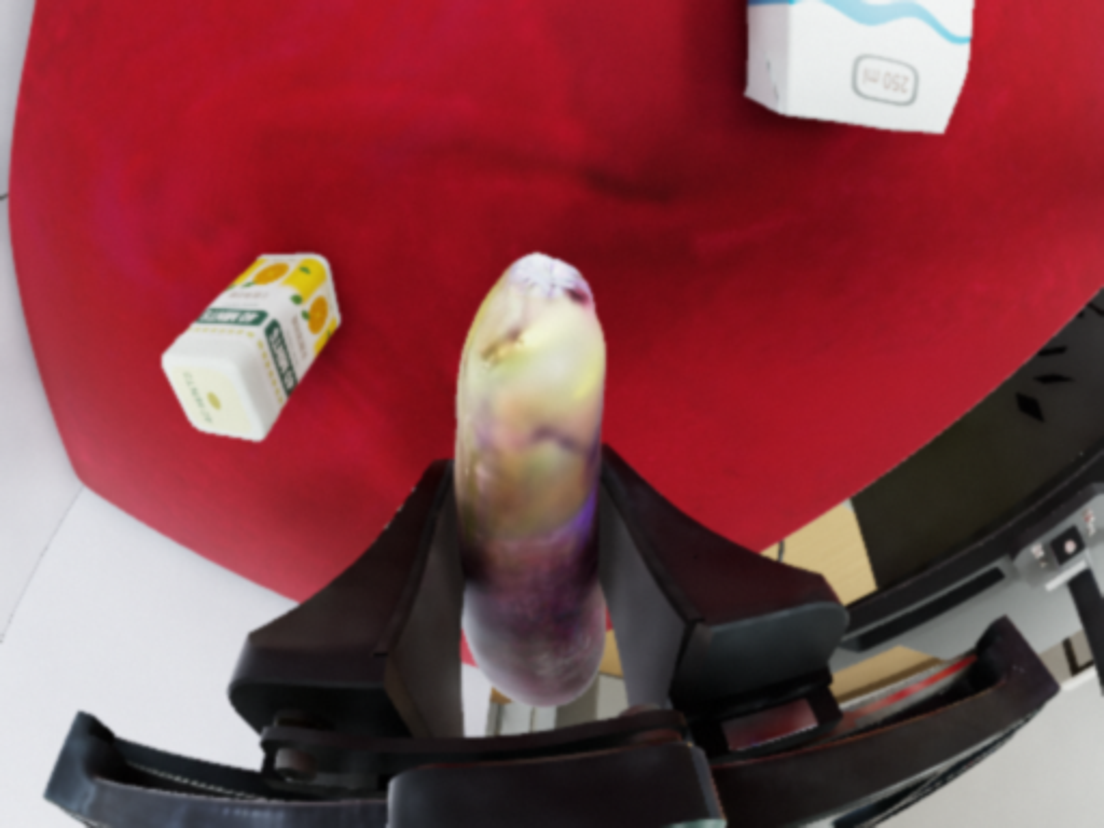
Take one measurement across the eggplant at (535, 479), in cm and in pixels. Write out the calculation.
Real size ≈ 2.8 cm
Endpoints: (455, 479), (598, 479)
Size in the image = 598 - 455 = 143 px
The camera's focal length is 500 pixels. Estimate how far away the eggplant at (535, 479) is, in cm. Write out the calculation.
Distance = focal length · real size / size in the image = 500 · 2.8 / 143 = 9.8 cm
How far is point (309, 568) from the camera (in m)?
0.43
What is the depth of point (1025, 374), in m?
0.35
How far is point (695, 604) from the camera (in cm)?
5.5
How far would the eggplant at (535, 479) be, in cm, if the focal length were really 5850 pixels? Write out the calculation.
Distance = focal length · real size / size in the image = 5850 · 2.8 / 143 = 114.5 cm
